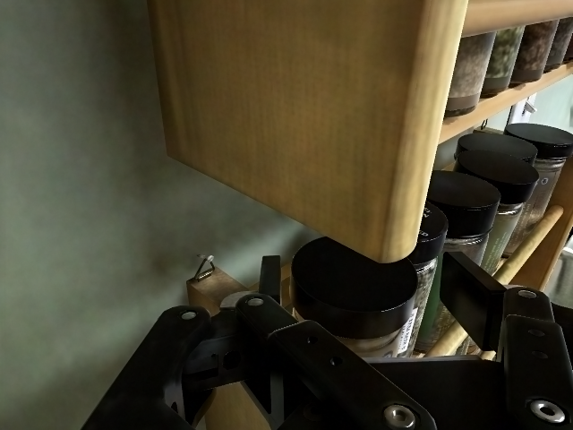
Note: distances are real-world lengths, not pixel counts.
Q: The spot at pixel (327, 346) from the spot at pixel (5, 11), distance? Answer in a sentence.
A: The real-world distance between the spot at pixel (327, 346) and the spot at pixel (5, 11) is approximately 0.113m.
Q: Next: the spot at pixel (175, 162) or the spot at pixel (222, 267), which is closer to the camera? Answer in a sentence.
A: Comparing the spot at pixel (175, 162) and the spot at pixel (222, 267), the smaller distance from the camera belongs to the spot at pixel (175, 162).
Q: Checking: how far is the spot at pixel (5, 11) from my camera right now? Answer in a sentence.
A: Measured from the camera, the spot at pixel (5, 11) is 0.103m away.
Q: How far does the camera sit from the spot at pixel (327, 295)? Answer in a sentence.
A: The range from the camera to the spot at pixel (327, 295) is 0.149m.
Q: Depth of the spot at pixel (177, 246) from the viewer? Answer in a sentence.
A: Judging by eye, the spot at pixel (177, 246) is 0.171m from the camera.
Q: Camera distance of the spot at pixel (327, 346)? Answer in a sentence.
A: The camera sees the spot at pixel (327, 346) at a depth of 0.090m.
Q: what depth is the spot at pixel (331, 60) at
Answer in a sentence.
A: The z-distance from the camera to the spot at pixel (331, 60) is 0.087m.
